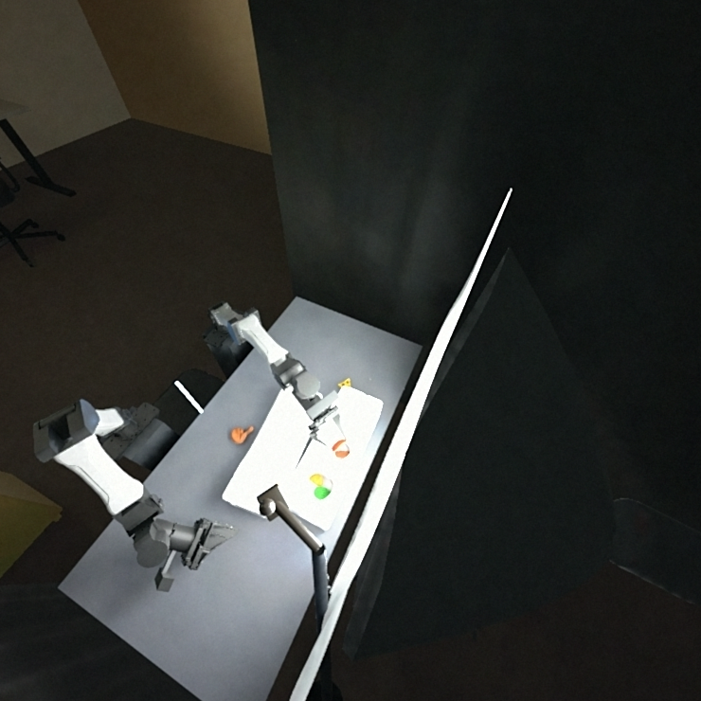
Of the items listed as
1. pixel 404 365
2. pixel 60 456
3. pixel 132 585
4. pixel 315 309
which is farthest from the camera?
pixel 315 309

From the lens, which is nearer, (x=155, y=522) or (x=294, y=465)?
(x=155, y=522)

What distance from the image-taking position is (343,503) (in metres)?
0.919

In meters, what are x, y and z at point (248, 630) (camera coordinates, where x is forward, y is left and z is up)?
(0.744, 0.252, -0.691)

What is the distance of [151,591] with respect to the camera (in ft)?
2.561

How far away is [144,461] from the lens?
40.57 inches

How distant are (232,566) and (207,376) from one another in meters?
1.130

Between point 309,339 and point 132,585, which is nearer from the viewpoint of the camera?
point 132,585

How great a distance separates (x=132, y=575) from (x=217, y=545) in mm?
263

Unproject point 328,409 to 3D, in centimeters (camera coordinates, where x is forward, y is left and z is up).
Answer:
(83.5, 6.2, -16.2)

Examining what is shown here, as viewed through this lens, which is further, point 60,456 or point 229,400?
point 229,400

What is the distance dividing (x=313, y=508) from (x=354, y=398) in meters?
0.344

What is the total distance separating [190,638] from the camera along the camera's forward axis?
73.1 cm

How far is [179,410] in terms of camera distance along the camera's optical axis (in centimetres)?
161.0

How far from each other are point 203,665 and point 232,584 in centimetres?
15.5

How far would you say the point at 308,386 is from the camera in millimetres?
769

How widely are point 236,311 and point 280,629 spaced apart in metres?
1.091

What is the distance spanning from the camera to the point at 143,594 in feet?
2.548

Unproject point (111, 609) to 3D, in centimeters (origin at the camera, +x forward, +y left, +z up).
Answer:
(75.7, 60.0, -65.0)

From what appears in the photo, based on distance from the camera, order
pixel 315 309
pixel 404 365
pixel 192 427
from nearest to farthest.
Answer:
1. pixel 192 427
2. pixel 404 365
3. pixel 315 309

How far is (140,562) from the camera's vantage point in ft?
2.096

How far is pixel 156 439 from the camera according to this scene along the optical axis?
1046 millimetres

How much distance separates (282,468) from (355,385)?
0.406 meters
